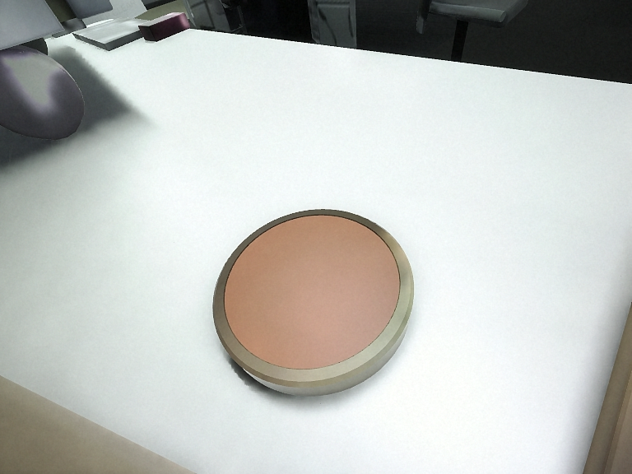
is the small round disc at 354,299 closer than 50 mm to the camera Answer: No
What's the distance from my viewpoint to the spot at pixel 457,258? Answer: 89 mm
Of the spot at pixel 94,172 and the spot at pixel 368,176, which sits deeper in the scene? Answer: The spot at pixel 94,172
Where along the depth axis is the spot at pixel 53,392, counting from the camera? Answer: 81 mm
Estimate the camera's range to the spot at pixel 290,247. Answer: 91 mm
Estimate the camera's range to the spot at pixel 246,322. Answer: 76 mm
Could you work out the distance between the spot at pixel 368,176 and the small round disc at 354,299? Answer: 63 mm
